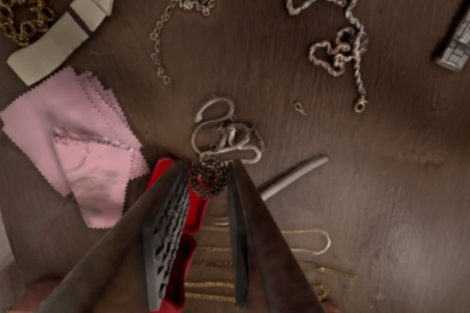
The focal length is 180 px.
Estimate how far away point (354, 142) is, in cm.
15.7
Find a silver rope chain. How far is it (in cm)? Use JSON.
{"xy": [357, 54], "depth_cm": 13.7}
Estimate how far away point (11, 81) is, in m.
0.146
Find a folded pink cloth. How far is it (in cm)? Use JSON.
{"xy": [79, 159], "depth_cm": 14.7}
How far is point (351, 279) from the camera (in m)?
0.186
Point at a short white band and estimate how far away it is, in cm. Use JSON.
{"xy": [100, 0], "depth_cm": 12.7}
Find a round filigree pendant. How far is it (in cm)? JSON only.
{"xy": [207, 175], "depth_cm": 8.9}
